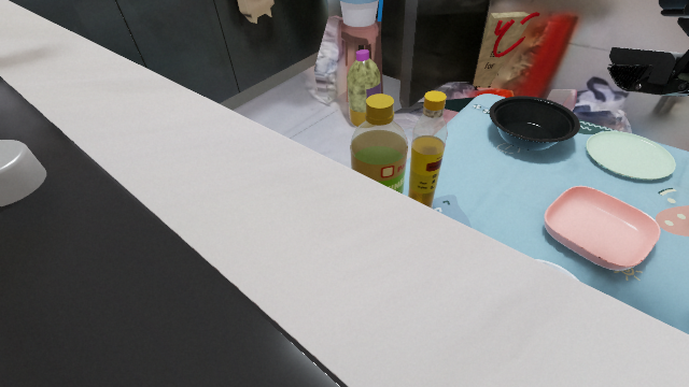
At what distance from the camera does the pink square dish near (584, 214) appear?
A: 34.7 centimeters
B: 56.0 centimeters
B
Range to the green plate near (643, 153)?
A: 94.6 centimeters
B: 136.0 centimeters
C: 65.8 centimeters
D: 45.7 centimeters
C
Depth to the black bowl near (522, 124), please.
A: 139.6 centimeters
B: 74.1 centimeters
B
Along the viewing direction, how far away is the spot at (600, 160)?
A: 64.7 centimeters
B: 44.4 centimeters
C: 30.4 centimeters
A
